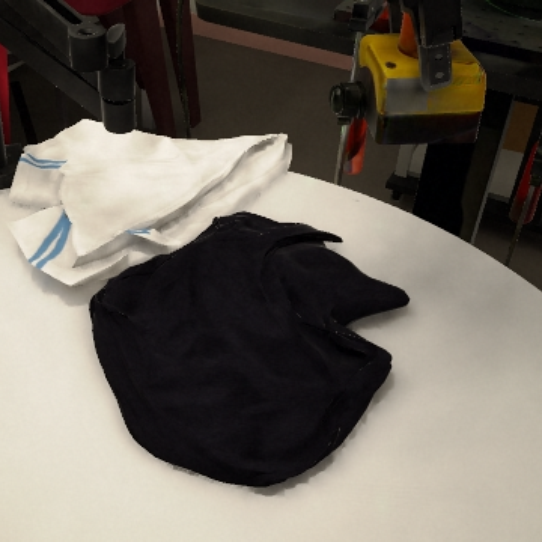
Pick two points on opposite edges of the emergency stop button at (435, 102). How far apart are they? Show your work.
Real span ≈ 10.8 cm
Edges: (359, 54), (478, 130)
Apparent span = √((478 - 359)² + (130 - 54)²) = 141 px
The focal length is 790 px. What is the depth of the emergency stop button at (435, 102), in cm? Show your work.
Depth = focal length × real span / apparent span = 790 × 10.8 / 141 = 60.5 cm
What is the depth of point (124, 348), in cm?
61.2
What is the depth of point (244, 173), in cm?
84.3
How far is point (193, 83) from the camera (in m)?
2.239
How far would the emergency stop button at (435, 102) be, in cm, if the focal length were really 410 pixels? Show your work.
Depth = focal length × real span / apparent span = 410 × 10.8 / 141 = 31.4 cm
